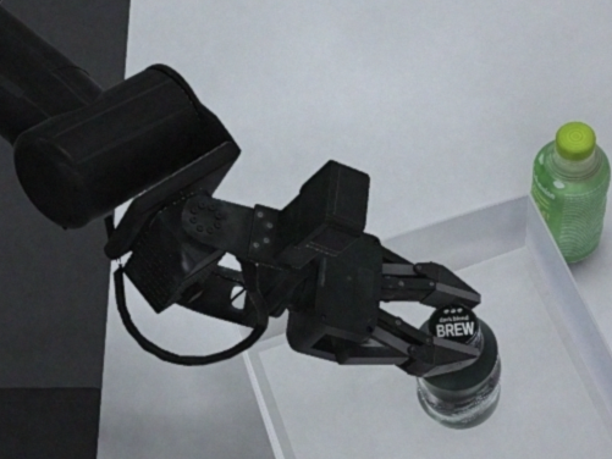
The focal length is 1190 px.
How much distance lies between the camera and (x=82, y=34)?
7.581 feet

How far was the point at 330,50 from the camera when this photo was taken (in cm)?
119.2

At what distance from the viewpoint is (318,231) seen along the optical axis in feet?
2.38

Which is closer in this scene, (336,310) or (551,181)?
(336,310)

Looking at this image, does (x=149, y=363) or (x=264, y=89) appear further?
(x=264, y=89)

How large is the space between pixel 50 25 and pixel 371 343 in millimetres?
1673

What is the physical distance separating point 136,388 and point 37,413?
676 millimetres

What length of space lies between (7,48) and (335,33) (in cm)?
44.5

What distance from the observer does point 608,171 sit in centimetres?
95.0

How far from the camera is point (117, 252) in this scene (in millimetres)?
822

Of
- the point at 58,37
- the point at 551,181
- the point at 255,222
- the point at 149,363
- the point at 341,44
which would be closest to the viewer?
the point at 255,222

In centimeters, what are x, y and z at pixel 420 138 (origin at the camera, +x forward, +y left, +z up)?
(112.4, -10.8, 8.6)

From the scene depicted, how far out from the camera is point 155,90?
82.0cm

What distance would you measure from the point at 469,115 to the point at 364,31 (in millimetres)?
149

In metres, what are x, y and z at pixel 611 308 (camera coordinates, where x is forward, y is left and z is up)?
(1.011, -0.258, -0.067)

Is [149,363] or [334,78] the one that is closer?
[149,363]

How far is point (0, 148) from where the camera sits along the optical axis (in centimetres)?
219.7

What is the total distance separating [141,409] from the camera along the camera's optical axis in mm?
1019

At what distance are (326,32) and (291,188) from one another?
188mm

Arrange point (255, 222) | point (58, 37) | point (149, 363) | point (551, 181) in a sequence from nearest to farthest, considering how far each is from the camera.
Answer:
point (255, 222) → point (551, 181) → point (149, 363) → point (58, 37)

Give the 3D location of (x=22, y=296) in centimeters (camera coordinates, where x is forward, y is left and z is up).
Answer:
(202.6, 48.7, -11.4)

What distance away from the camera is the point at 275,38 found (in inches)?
47.60

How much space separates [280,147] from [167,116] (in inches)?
13.08
